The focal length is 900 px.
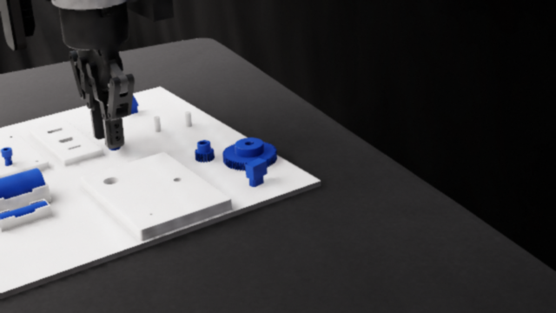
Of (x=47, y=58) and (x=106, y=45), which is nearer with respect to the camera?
(x=106, y=45)

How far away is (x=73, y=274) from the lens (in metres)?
0.843

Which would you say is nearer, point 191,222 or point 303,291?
point 303,291

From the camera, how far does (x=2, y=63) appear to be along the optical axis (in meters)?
2.119

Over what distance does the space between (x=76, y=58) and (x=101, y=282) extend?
35.1cm

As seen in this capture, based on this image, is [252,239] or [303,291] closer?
[303,291]

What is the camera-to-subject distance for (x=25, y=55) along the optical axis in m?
2.133

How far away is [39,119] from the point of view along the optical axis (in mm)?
1182

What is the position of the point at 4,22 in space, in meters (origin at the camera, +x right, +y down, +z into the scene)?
(-0.148, -0.073, 0.488)

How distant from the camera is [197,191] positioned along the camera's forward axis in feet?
3.093

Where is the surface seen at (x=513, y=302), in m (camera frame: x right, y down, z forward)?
(0.202, 0.125, 0.772)

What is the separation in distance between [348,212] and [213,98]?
378 millimetres

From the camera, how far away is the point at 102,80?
1019 mm

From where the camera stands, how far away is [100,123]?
108.4 cm

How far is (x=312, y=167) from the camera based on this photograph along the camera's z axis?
1030mm

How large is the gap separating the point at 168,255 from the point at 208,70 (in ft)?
1.736

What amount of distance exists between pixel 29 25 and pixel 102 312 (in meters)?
0.364
